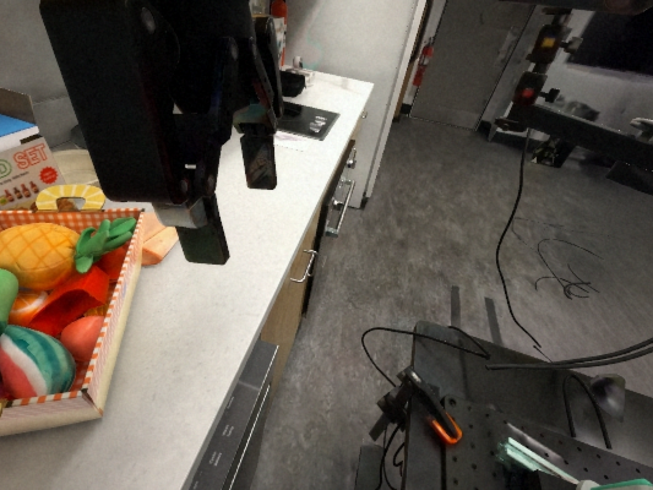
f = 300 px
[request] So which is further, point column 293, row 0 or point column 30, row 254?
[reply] point column 293, row 0
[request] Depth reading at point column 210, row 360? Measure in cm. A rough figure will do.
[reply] 37
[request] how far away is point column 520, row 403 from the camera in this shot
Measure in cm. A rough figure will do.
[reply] 50
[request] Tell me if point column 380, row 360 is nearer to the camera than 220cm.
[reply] yes
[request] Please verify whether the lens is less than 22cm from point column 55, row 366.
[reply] no
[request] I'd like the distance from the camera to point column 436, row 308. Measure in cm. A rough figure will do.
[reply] 172
